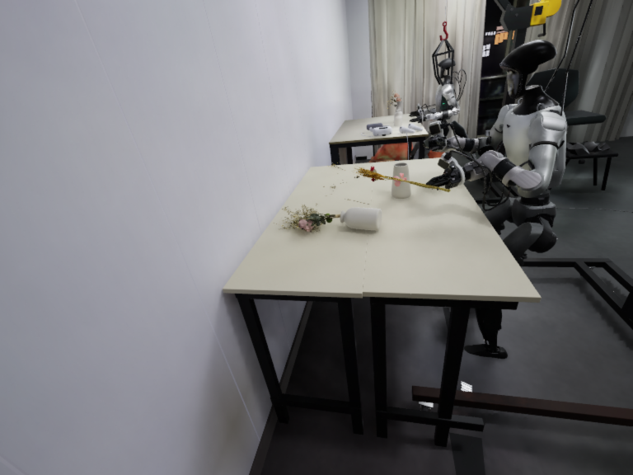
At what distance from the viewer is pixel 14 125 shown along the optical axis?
1.235ft

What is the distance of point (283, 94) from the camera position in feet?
4.542

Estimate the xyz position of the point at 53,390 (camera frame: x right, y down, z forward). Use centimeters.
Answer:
(-37.9, 22.1, 41.7)

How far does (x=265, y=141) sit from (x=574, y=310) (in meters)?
1.774

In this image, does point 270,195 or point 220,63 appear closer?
point 220,63

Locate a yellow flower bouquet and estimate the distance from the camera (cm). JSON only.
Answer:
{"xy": [372, 174], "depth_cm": 102.9}

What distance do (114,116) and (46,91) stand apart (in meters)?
0.106

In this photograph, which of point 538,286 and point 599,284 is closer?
point 599,284

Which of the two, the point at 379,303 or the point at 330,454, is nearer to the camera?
the point at 379,303

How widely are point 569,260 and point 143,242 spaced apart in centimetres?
213.8

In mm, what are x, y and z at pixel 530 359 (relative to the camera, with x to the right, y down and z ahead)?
(970, 555, 1310)

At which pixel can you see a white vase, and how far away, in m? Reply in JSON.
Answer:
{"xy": [363, 218], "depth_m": 0.985}

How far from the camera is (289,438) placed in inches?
45.36

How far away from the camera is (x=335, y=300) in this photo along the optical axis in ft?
2.626

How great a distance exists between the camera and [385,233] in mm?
989

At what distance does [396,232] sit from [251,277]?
50.4 centimetres

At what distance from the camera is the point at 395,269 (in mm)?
810

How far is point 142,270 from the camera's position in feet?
1.871

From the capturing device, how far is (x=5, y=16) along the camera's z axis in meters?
0.369
